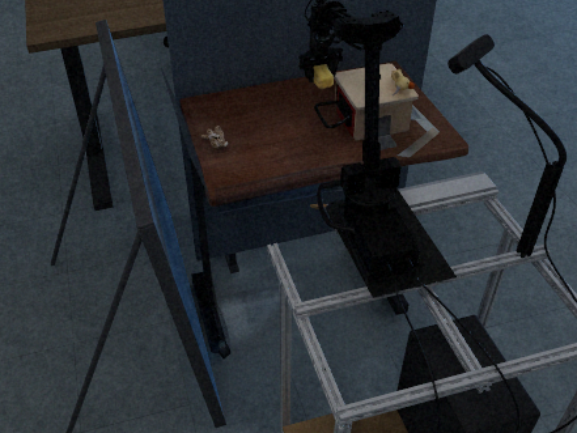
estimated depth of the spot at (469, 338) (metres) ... 1.44
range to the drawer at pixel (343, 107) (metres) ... 1.54
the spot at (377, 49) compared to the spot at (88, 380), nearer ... spot at (377, 49)
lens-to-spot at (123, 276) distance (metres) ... 1.36
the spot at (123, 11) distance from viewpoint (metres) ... 1.98
